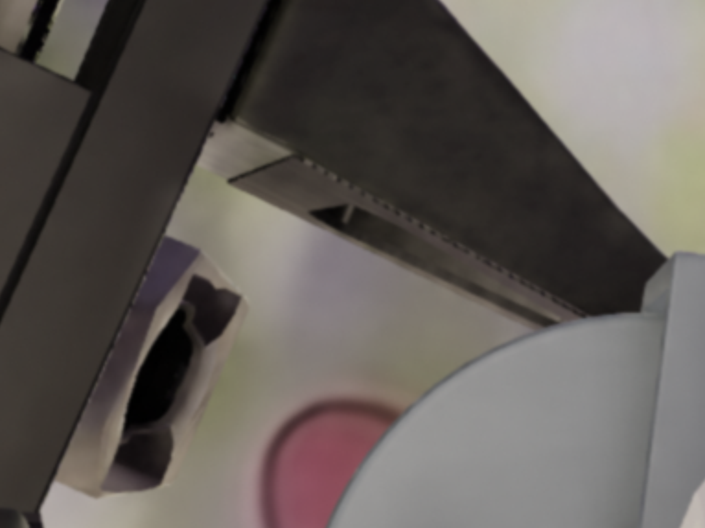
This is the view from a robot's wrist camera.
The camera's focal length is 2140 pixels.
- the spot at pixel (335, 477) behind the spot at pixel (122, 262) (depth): 8.2 inches
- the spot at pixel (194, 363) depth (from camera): 11.7 inches
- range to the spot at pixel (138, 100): 6.7 inches
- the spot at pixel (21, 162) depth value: 6.7 inches
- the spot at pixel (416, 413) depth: 6.2 inches
